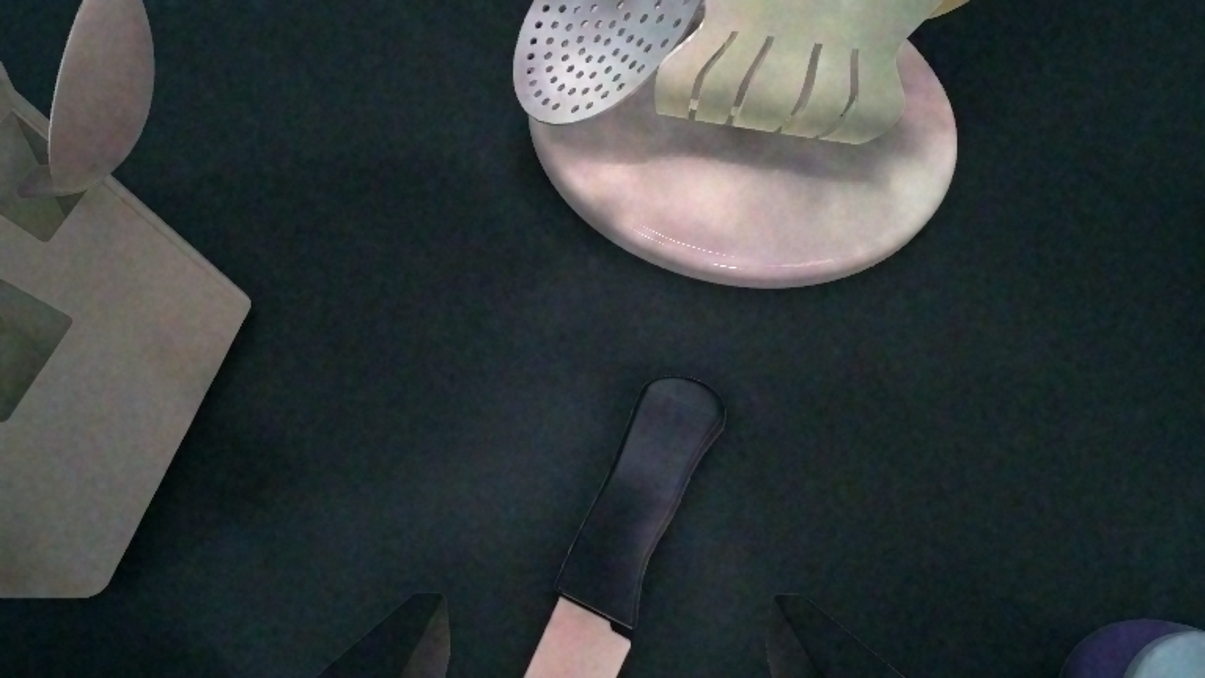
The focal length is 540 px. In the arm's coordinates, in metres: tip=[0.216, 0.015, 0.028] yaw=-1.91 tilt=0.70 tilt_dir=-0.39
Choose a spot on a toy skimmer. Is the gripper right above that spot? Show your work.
Toy skimmer: pixel (637, 10)
Spot straight below the gripper: (598, 615)
Offset right in the picture ≈ 0.007 m
Offset up in the picture ≈ 0.136 m
Picture right, in the arm's axes = (cos(yaw), sin(yaw)) = (cos(-1.91), sin(-1.91)) = (-0.333, -0.943)
Picture up, in the arm's axes = (-sin(yaw), cos(yaw)) = (0.943, -0.333)
Move = offset right × picture right + offset up × picture up = 0.007 × (-0.333, -0.943) + 0.136 × (0.943, -0.333) = (0.126, -0.052) m
New position = tip + move = (0.216, 0.015) + (0.126, -0.052) = (0.342, -0.037) m
Distance to move = √(0.126² + (-0.052)²) = 0.136 m
Lined up (within 0.02 m)? 0.136 ≥ 0.02, so no
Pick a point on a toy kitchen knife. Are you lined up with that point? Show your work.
Toy kitchen knife: pixel (669, 433)
Spot straight below the gripper: (598, 615)
Offset right in the picture ≈ 0.015 m
Offset up in the picture ≈ 0.037 m
Picture right, in the arm's axes = (cos(yaw), sin(yaw)) = (cos(-1.91), sin(-1.91)) = (-0.333, -0.943)
Picture up, in the arm's axes = (-sin(yaw), cos(yaw)) = (0.943, -0.333)
Move = offset right × picture right + offset up × picture up = 0.015 × (-0.333, -0.943) + 0.037 × (0.943, -0.333) = (0.030, -0.026) m
New position = tip + move = (0.216, 0.015) + (0.030, -0.026) = (0.246, -0.011) m
Distance to move = √(0.030² + (-0.026)²) = 0.040 m
Lined up (within 0.02 m)? 0.040 ≥ 0.02, so no
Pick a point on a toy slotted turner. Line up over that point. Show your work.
Toy slotted turner: pixel (884, 94)
Spot straight below the gripper: (598, 615)
Offset right in the picture ≈ 0.056 m
Offset up in the picture ≈ 0.098 m
Picture right, in the arm's axes = (cos(yaw), sin(yaw)) = (cos(-1.91), sin(-1.91)) = (-0.333, -0.943)
Picture up, in the arm's axes = (-sin(yaw), cos(yaw)) = (0.943, -0.333)
Move = offset right × picture right + offset up × picture up = 0.056 × (-0.333, -0.943) + 0.098 × (0.943, -0.333) = (0.074, -0.085) m
New position = tip + move = (0.216, 0.015) + (0.074, -0.085) = (0.290, -0.070) m
Distance to move = √(0.074² + (-0.085)²) = 0.113 m
Lined up to begin with (within 0.02 m)? 0.113 ≥ 0.02, so no
